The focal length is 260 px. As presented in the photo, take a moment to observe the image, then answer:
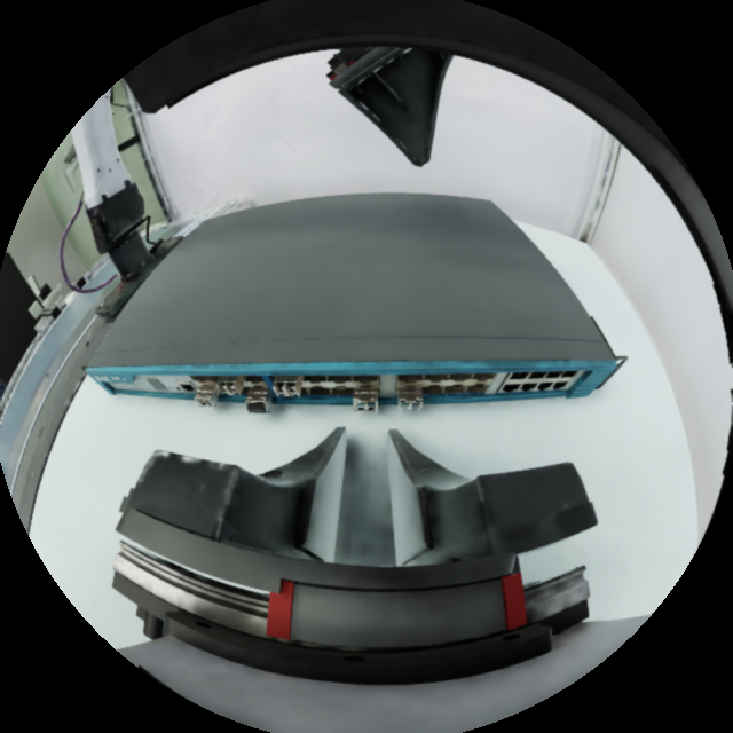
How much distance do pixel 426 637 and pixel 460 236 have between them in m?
0.261

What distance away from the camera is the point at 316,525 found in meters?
0.068

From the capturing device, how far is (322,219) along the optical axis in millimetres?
247

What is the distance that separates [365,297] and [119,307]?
1.231 feet

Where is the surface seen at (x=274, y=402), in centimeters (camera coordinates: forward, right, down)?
(16.6, -6.2, 2.4)

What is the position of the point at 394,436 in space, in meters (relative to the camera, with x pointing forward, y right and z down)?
(0.126, 0.014, 0.035)

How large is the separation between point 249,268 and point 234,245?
6.8 cm

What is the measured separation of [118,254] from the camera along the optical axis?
236mm

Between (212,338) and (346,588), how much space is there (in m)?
0.166

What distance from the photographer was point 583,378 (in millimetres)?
137

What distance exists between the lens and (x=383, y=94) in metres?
0.097

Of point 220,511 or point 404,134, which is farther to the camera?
point 404,134

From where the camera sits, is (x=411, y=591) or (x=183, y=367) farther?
(x=183, y=367)

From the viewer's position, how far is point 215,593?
0.90 inches

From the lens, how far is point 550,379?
0.141 m

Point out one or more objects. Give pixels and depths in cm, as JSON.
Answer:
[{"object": "dark grey network switch", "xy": [384, 266], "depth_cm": 18.2}]

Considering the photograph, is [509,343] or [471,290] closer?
[509,343]

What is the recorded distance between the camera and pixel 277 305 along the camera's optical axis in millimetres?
163
